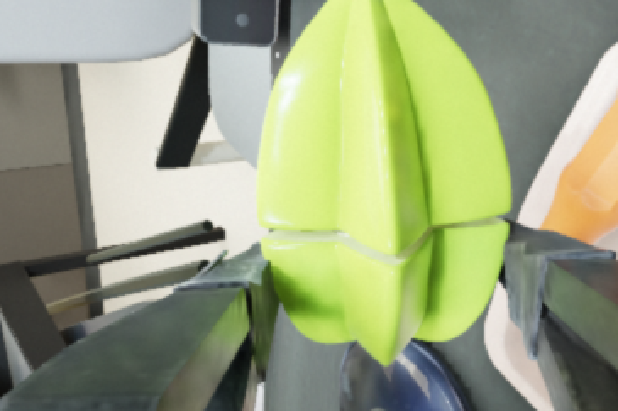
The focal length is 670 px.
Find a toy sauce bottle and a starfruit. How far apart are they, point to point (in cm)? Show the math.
Toy sauce bottle: at (608, 185), depth ~ 21.4 cm
Starfruit: at (351, 112), depth ~ 11.9 cm
Gap across the image ~ 8.1 cm
Depth gap = 21.4 - 11.9 = 9.5 cm
Total distance = sqrt(gap across the image**2 + depth gap**2) = sqrt(8.1**2 + 9.5**2) = 12.5 cm
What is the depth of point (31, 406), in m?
0.077
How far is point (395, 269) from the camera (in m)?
0.121
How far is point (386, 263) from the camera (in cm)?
12.2
